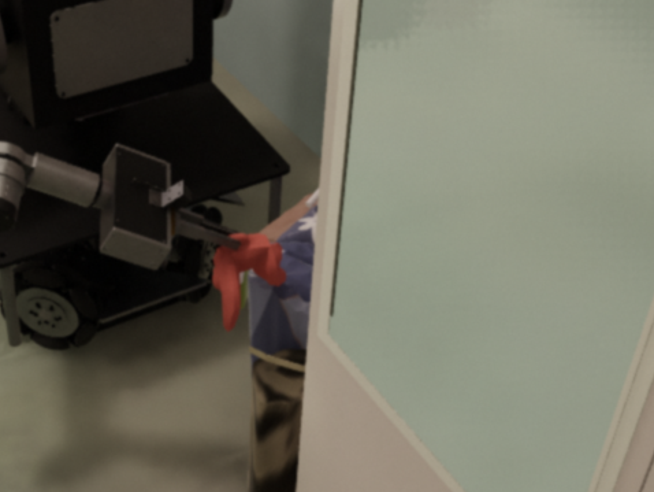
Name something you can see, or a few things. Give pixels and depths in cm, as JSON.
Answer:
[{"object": "red cloth", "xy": [225, 277], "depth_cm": 163.3}]

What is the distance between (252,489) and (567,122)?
3.765ft

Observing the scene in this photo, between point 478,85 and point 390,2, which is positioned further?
point 390,2

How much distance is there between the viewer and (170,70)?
6.064ft

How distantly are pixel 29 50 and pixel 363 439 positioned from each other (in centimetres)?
74.2

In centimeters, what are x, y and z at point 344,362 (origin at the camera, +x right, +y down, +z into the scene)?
(1.8, 12.3, 130.8)

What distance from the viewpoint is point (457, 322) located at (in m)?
1.08

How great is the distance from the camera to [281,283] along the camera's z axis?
5.523 ft

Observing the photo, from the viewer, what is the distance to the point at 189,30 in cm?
181.7

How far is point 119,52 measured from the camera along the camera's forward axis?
177.3cm

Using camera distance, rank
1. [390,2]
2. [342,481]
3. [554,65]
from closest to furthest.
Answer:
[554,65]
[390,2]
[342,481]

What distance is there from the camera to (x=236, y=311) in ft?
5.32

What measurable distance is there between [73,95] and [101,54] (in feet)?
0.24

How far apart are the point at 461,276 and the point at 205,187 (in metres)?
0.96

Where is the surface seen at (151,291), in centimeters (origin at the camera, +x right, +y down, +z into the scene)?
(-28.9, 7.4, 203.6)

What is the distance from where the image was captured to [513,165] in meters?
0.94

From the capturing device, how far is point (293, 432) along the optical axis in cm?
177.9
